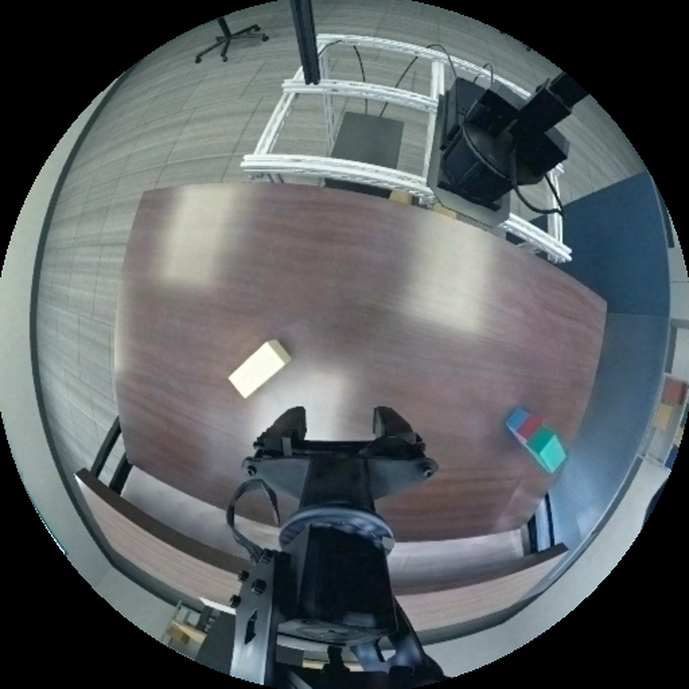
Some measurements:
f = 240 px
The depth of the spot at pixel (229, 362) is 0.257 m.
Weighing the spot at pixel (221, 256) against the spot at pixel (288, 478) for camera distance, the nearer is the spot at pixel (288, 478).
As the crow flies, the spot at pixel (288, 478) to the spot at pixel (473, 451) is 0.268 m.
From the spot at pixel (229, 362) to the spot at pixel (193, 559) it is 0.247 m.
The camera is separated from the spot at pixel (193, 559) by 0.156 m.
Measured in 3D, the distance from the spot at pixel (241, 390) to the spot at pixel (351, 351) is 0.123 m.
